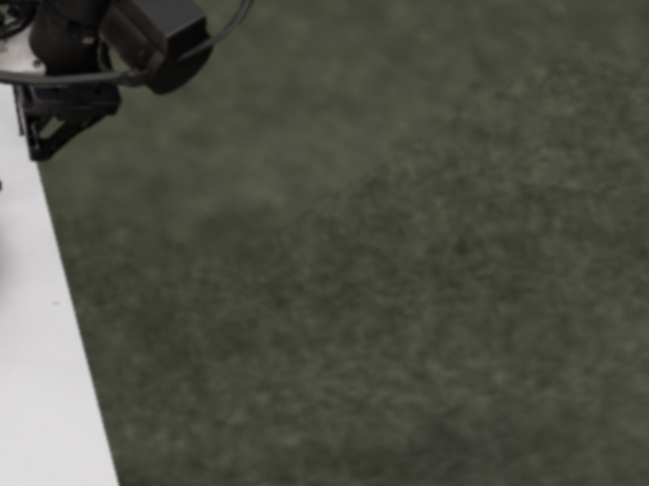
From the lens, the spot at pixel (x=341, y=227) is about 5.2 m away.
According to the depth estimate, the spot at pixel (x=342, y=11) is 5.4 m from the camera.
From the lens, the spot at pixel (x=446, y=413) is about 5.1 m away.
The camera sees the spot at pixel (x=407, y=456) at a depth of 5.1 m.
